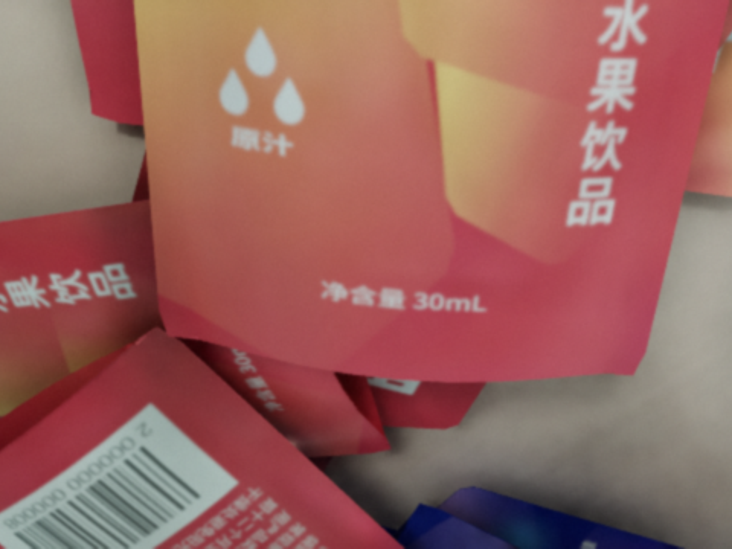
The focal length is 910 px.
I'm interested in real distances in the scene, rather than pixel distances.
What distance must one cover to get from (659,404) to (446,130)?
9.3 cm

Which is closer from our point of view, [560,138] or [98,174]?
[560,138]

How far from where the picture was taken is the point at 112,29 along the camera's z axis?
0.421ft

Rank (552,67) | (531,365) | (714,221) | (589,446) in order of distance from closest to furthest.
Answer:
1. (552,67)
2. (531,365)
3. (714,221)
4. (589,446)

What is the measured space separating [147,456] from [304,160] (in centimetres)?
5.9

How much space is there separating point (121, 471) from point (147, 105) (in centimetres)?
5.9

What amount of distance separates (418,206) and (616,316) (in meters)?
0.032

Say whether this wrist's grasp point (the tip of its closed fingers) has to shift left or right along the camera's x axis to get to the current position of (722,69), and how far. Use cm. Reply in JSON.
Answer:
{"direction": "right", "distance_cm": 4.5}

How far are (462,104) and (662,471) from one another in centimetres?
11.1

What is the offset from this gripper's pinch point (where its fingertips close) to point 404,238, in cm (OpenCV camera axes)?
(0.0, 1.2, 2.0)

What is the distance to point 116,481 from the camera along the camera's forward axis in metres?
0.139

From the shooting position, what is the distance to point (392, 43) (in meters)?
0.095

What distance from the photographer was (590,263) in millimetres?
110

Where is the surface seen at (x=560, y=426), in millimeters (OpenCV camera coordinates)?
(38, 29, 174)

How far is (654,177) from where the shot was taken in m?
0.106

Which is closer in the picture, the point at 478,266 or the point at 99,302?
the point at 478,266

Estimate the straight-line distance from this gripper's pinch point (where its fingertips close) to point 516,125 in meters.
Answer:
0.018

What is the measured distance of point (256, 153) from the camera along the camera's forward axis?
0.105 meters

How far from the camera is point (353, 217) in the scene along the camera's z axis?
0.106 meters

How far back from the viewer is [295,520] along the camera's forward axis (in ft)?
0.488

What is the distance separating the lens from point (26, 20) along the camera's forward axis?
13.9 centimetres

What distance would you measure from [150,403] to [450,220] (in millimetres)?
58

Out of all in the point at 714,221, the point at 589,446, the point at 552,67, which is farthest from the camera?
the point at 589,446

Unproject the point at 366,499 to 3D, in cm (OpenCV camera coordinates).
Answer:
(0.0, 4.7, 18.9)

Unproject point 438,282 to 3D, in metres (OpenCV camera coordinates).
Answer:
(0.009, 0.001, 0.109)
